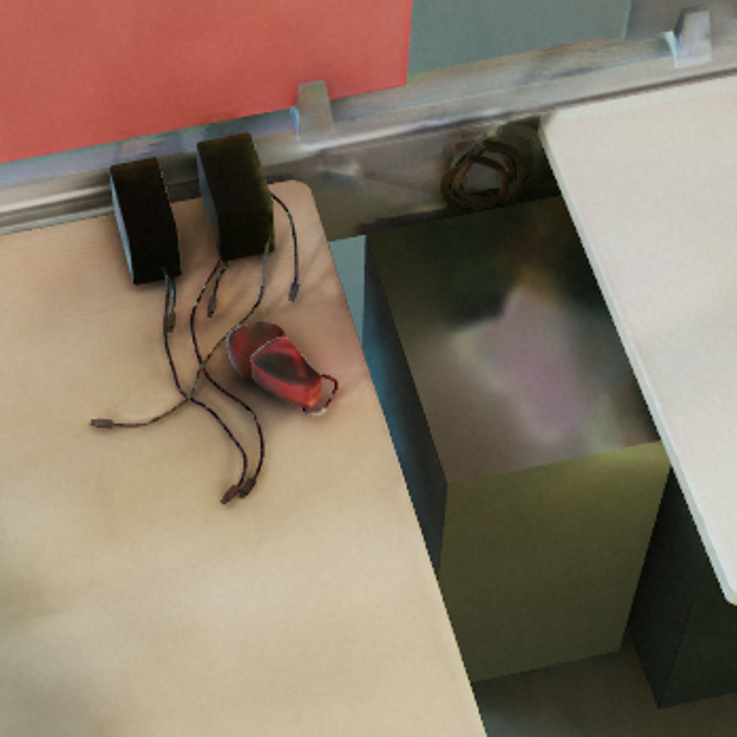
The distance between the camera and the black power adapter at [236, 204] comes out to 2.46 meters.
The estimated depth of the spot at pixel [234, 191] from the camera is 2.47 meters.
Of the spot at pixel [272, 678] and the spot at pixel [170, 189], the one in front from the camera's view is the spot at pixel [272, 678].
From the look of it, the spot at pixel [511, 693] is 2.99 meters from the camera.
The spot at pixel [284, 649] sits 2.20 meters from the camera.
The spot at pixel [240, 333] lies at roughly 2.41 meters from the camera.
